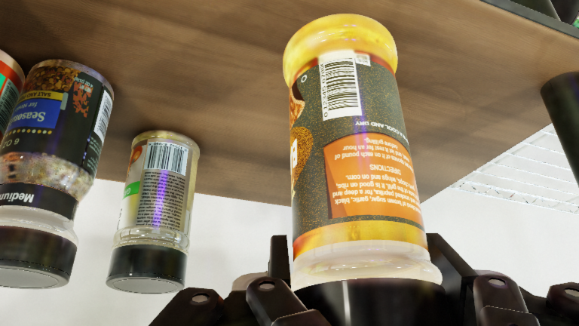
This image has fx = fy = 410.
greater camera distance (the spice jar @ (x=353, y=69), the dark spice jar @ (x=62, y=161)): The dark spice jar.
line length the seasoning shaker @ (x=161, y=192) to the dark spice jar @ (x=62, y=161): 8.3 cm.
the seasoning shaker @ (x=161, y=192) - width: 5.1 cm.
